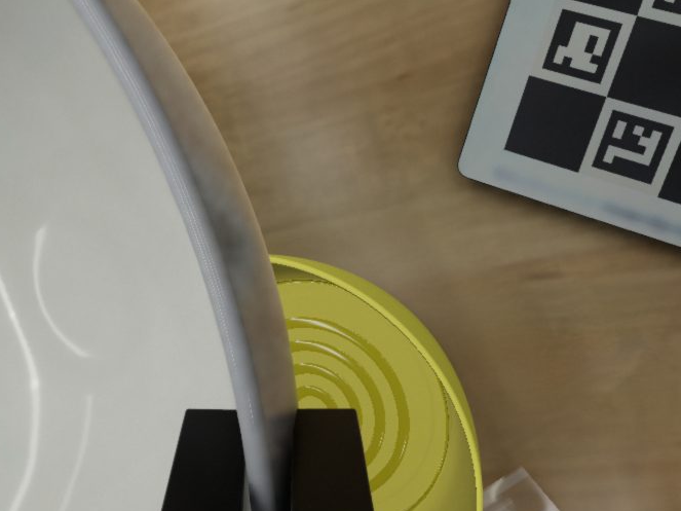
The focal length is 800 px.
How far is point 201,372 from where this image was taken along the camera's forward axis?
5.89 inches

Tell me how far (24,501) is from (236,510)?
125 millimetres

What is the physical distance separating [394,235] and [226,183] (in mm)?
161

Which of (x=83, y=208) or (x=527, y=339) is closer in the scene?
(x=83, y=208)

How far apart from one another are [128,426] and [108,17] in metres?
0.115

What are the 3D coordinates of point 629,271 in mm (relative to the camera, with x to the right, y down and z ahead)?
(77, 4, 220)

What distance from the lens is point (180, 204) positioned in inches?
2.79

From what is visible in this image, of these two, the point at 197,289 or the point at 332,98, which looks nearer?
the point at 197,289

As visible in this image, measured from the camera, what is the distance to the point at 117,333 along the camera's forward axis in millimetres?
170

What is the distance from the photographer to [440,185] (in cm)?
23.2

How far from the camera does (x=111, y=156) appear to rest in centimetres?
15.2

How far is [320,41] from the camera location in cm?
23.5

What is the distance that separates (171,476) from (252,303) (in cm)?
1.8

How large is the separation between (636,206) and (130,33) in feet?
0.543

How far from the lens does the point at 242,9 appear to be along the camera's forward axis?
24.1 cm

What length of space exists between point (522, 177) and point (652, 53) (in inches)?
1.68

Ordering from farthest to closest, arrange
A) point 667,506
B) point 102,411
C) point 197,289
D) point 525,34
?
1. point 667,506
2. point 525,34
3. point 102,411
4. point 197,289

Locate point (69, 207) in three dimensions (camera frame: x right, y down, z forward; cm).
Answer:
(-5.8, -1.0, 16.8)

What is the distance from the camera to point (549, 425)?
236 millimetres

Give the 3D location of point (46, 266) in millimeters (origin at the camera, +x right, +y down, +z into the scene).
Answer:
(-66, 3, 175)

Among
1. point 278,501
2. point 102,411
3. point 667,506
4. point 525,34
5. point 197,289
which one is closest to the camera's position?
point 278,501

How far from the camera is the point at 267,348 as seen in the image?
0.258ft

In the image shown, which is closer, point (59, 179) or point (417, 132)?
point (59, 179)
